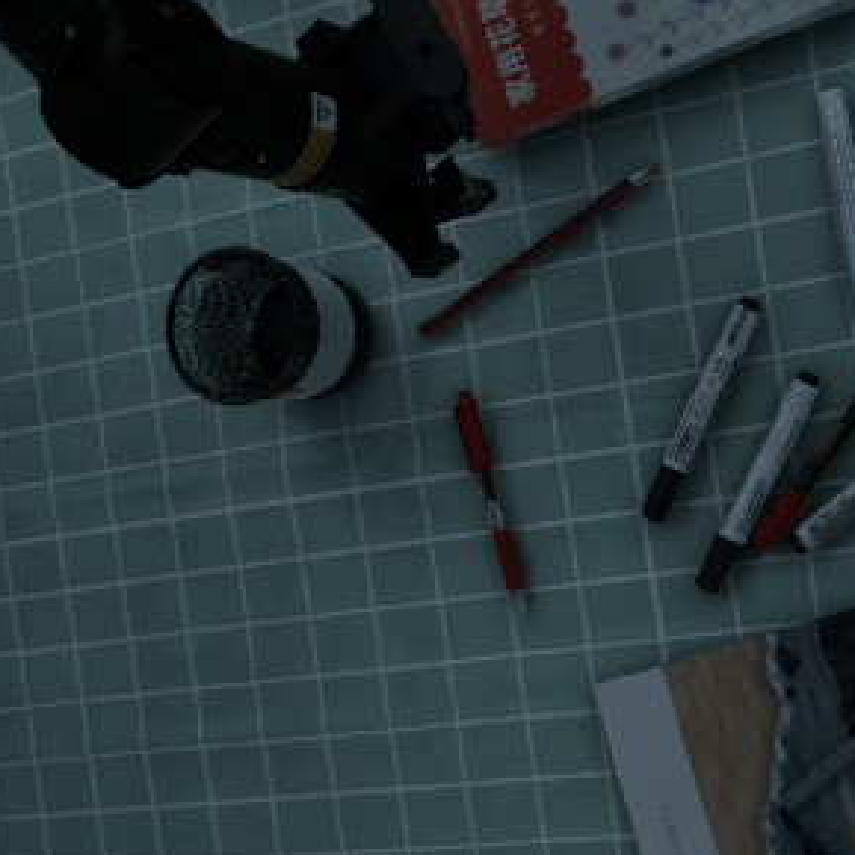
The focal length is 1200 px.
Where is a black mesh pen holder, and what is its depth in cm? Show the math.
Position in the image: (335, 341)
Opposite edges: (166, 325), (372, 325)
Apparent span = 372 − 166 = 206 px
Real span ≈ 12.4 cm
Distance = focal length × real span / apparent span = 1200 × 12.4 / 206 = 72.2 cm
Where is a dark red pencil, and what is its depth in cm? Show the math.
Position in the image: (477, 294)
Opposite edges: (420, 333), (656, 165)
Apparent span = √((656 − 420)² + (333 − 165)²) = 290 px
Real span ≈ 18.0 cm
Distance = focal length × real span / apparent span = 1200 × 18.0 / 290 = 74.5 cm
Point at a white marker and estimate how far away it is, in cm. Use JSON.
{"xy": [850, 196], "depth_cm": 67.2}
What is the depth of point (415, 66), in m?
0.539
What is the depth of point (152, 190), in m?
0.823
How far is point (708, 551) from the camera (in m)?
0.703
